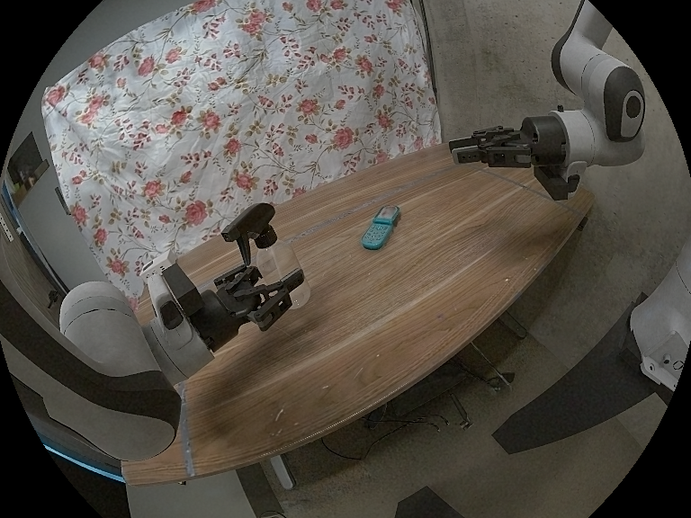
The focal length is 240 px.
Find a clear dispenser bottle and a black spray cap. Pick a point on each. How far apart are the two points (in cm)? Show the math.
Clear dispenser bottle: at (284, 263), depth ≈ 32.9 cm
Black spray cap: at (260, 219), depth ≈ 30.1 cm
Gap in the image plane ≈ 6.3 cm
Depth gap = 32.9 - 30.1 = 2.8 cm
Total distance = √(gap in the image plane² + depth gap²) = √(6.3² + 2.8²) = 6.9 cm
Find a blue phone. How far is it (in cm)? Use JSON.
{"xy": [383, 220], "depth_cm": 56.9}
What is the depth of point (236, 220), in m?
0.272
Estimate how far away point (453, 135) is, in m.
1.027
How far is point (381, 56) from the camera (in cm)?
72.4
